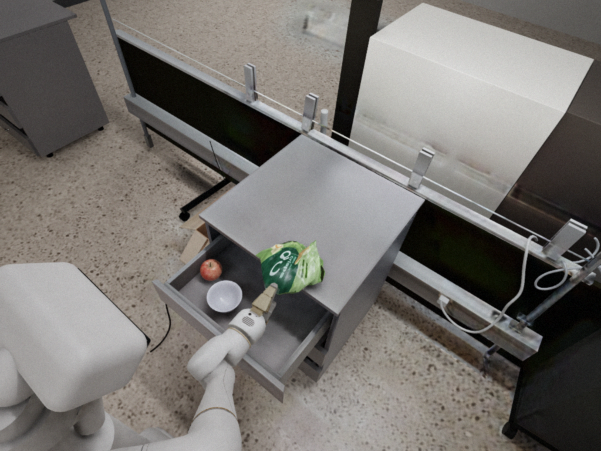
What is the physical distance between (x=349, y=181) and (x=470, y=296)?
2.418ft

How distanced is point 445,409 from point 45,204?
2524mm

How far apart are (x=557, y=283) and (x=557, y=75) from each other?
0.795m

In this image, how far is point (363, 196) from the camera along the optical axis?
4.627ft

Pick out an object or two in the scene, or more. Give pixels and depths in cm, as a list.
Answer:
- white bowl (217, 295): 134.1 cm
- green chip bag (297, 263): 112.9 cm
- red apple (212, 273): 135.2 cm

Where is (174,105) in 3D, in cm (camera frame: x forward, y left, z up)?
(220.4, 75.3, 71.1)

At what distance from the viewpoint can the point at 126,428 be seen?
2.774 ft

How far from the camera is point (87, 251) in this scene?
83.04 inches

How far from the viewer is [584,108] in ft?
4.231

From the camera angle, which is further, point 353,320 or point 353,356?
point 353,356

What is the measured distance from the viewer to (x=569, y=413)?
133.7 centimetres

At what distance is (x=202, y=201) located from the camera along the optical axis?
7.836ft

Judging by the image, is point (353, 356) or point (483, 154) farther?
point (353, 356)

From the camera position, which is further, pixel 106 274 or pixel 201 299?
pixel 106 274

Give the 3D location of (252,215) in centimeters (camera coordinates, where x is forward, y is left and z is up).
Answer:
(132.2, 17.3, 3.7)

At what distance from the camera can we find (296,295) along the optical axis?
1.387m

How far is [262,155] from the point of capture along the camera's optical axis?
6.398 ft

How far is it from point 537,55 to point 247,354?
1.624 meters
